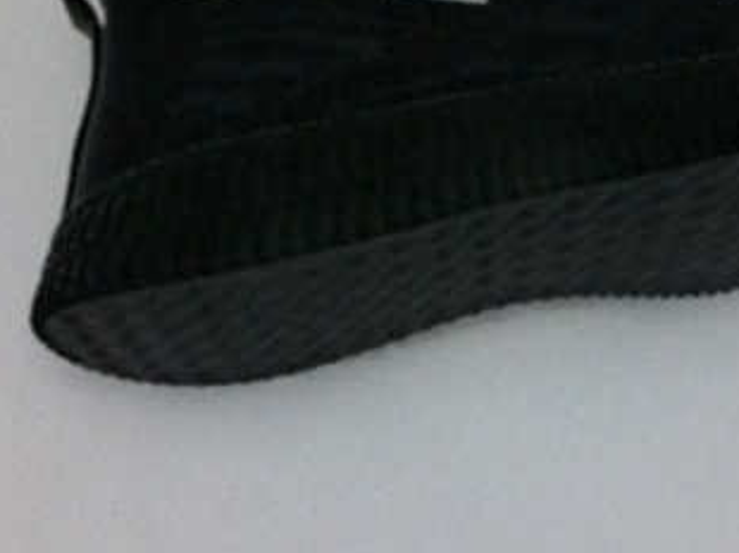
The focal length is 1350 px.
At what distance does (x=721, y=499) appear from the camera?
349mm

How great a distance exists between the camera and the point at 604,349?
0.367 metres

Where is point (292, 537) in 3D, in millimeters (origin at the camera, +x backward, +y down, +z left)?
(-346, 65, 19)

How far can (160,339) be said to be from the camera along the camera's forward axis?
321 mm

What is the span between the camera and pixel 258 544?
1.133 ft

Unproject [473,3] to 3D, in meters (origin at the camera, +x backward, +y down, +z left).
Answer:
(-0.309, -0.063, -0.024)

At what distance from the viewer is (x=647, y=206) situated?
0.305 metres

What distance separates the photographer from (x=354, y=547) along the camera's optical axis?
345mm

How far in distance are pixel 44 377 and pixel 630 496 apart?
15.7 cm

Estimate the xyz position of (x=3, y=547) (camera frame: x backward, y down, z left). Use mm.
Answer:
(-346, 67, 91)

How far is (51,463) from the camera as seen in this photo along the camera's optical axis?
35.5 cm

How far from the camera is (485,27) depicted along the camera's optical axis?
0.304m

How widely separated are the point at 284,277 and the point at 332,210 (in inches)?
0.77

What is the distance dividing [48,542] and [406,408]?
0.096 m

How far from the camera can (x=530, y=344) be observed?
368mm
